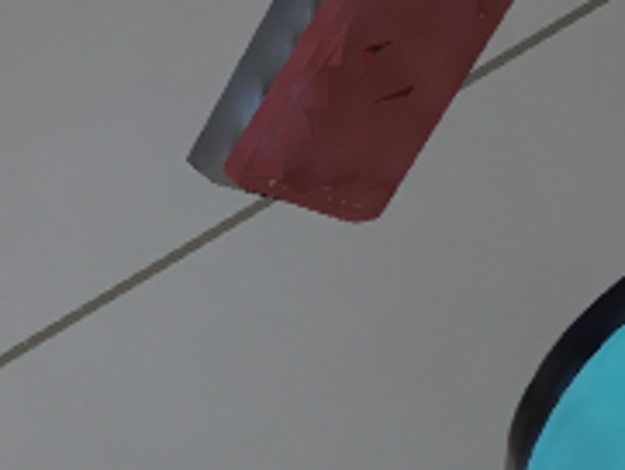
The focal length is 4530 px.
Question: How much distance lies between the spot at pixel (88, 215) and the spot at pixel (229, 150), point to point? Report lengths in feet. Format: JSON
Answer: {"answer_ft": 4.8}

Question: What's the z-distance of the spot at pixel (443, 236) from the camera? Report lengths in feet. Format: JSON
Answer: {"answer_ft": 5.9}

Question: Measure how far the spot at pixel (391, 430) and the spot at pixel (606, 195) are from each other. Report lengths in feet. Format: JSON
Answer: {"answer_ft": 0.5}

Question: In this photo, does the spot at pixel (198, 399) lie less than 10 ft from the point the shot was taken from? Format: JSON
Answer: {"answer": true}

